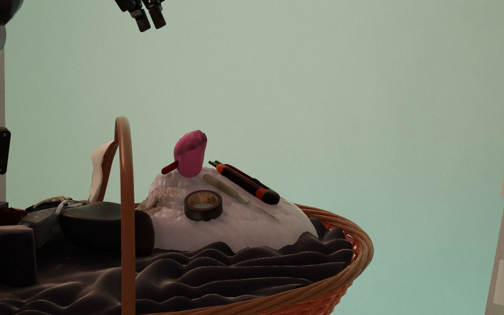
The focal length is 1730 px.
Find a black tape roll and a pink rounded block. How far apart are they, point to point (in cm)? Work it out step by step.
Black tape roll: pixel (213, 200), depth ≈ 244.5 cm
Pink rounded block: pixel (185, 152), depth ≈ 249.1 cm
Difference in the image plane ≈ 7.9 cm
Depth difference = 249.1 - 244.5 = 4.6 cm
Total distance = sqrt(difference in the image plane^2 + depth difference^2) = sqrt(7.9^2 + 4.6^2) = 9.1 cm
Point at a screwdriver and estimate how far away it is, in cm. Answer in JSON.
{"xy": [213, 183], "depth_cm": 248.8}
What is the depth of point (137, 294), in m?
2.160
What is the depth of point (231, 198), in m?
2.469
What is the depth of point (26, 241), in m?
2.226
